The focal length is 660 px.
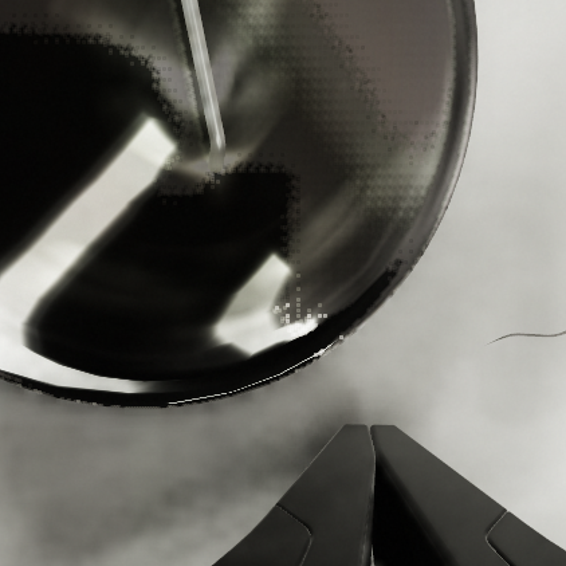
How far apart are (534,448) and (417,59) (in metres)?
0.079

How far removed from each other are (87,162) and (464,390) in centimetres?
7.7

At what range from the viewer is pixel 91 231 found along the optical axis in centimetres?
8.6

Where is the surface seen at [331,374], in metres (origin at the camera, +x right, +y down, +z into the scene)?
(0.008, 0.015, 0.109)

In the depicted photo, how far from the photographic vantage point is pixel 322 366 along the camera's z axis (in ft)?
0.356

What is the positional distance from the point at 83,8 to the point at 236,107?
0.022 meters

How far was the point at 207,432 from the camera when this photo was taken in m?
0.103

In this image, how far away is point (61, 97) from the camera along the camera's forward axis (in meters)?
0.081

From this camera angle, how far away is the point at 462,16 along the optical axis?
0.338 feet

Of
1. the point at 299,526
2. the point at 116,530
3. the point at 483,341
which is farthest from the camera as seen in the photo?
the point at 483,341

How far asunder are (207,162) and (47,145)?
20mm

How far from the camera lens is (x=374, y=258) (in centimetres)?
10.6

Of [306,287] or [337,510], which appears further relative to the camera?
[306,287]

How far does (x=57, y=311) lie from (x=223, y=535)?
4.7 cm

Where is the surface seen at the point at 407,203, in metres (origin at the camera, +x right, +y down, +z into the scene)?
(0.020, -0.013, 0.106)

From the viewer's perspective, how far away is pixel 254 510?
0.109 m

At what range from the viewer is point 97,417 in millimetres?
96

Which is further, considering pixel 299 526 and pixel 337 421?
pixel 337 421

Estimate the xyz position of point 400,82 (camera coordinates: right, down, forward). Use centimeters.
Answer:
(1.8, -3.0, 10.0)

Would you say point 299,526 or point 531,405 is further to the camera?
point 531,405

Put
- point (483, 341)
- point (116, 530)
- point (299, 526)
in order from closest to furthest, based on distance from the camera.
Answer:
1. point (299, 526)
2. point (116, 530)
3. point (483, 341)

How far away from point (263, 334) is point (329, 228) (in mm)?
19

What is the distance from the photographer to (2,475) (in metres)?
0.092
